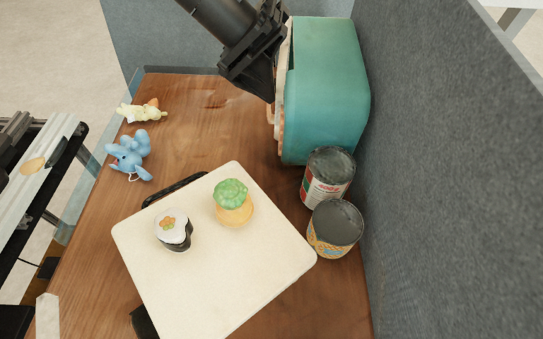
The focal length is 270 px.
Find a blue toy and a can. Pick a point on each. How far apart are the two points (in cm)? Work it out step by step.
Blue toy: at (131, 154), depth ≈ 40.6 cm
Can: at (333, 235), depth ≈ 32.5 cm
Offset across the image ≈ 30.1 cm
Depth offset = 40.6 - 32.5 = 8.1 cm
Total distance = √(offset across the image² + depth offset²) = √(30.1² + 8.1²) = 31.2 cm
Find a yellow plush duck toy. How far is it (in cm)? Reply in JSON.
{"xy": [134, 114], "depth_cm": 46.7}
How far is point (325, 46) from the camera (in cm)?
37.5
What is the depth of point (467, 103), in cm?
18.3
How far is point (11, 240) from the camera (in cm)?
38.3
